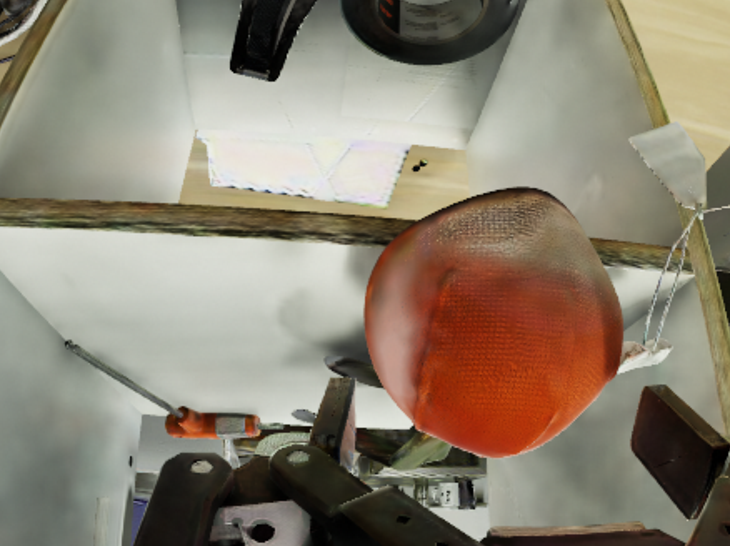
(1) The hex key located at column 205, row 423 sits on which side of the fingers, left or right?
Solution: Left.
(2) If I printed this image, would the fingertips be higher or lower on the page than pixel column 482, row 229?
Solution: Lower.
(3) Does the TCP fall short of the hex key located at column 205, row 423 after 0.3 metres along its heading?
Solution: No.
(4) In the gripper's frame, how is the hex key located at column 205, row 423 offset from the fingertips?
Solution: 0.170 metres to the left, 0.136 metres down, 0.210 metres forward.
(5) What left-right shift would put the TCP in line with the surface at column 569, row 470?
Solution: 0.070 metres to the right.
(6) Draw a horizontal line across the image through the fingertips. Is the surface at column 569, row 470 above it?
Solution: No.
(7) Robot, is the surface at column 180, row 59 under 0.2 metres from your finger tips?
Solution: No.
